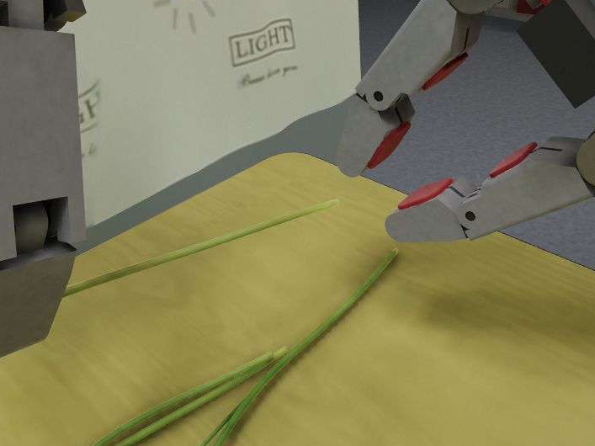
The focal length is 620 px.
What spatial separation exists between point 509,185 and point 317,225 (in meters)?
0.285

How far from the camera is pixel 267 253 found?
0.549 metres

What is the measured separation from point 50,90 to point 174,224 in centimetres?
39.8

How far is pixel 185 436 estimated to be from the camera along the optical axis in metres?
0.397

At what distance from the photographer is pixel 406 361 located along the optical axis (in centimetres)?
42.9

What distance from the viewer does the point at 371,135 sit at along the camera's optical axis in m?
0.349

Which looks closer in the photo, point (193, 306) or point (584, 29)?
point (584, 29)

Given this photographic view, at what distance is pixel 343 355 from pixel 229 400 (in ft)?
0.279

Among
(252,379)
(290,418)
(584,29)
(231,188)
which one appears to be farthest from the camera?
(231,188)

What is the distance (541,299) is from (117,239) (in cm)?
37.8

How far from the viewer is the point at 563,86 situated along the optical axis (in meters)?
0.246

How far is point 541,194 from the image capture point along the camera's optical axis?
30.0 centimetres

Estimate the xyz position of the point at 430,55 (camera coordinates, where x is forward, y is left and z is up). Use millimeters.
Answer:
(304, -66, 82)

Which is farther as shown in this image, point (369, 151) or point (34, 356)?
point (34, 356)

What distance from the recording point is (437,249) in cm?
53.1

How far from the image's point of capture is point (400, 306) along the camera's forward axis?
18.73 inches

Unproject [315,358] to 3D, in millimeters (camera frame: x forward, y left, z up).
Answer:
(441, -13, -96)

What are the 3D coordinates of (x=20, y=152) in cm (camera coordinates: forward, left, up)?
(20.3, 8.8, 2.2)

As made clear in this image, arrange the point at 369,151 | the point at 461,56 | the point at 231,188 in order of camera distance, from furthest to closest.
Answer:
the point at 231,188
the point at 369,151
the point at 461,56

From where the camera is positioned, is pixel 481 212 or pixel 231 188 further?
pixel 231 188

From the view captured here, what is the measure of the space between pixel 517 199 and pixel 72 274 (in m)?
0.394

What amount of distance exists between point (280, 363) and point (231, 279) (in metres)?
0.123

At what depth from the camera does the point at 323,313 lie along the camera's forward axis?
47.8 centimetres
